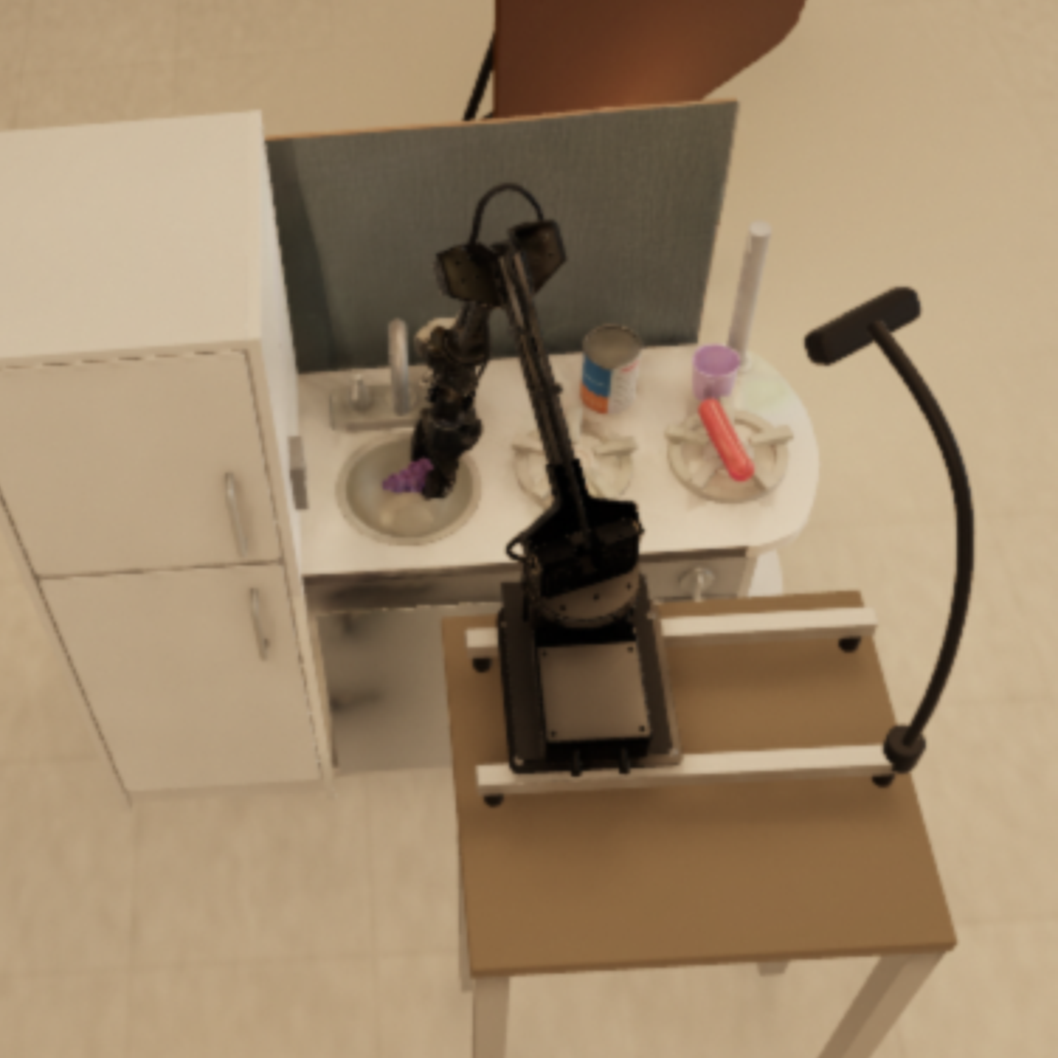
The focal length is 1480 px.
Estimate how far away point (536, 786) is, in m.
1.278
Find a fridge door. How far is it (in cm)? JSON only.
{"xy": [161, 665], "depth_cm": 170.3}
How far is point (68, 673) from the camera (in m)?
1.712
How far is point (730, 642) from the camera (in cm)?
135.4
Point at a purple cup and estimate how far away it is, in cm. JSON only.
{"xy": [707, 381], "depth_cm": 163.6}
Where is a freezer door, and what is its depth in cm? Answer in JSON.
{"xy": [133, 426], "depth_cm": 136.3}
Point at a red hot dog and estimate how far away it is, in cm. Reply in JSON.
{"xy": [716, 417], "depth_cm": 161.2}
